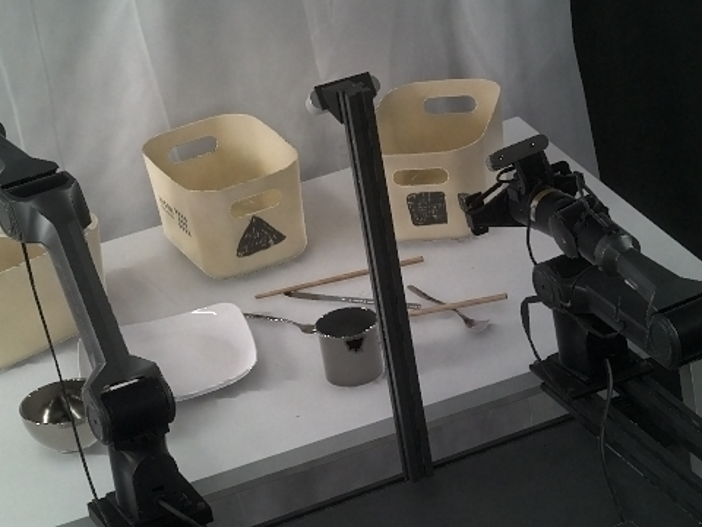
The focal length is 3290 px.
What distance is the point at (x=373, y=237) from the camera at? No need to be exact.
3.9 m
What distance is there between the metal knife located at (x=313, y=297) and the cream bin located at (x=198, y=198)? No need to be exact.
0.2 m
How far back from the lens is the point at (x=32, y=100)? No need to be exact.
4.7 m
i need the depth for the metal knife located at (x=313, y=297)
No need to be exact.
4.5 m
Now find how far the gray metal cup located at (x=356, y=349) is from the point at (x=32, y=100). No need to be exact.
0.8 m
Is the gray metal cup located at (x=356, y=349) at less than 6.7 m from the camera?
yes
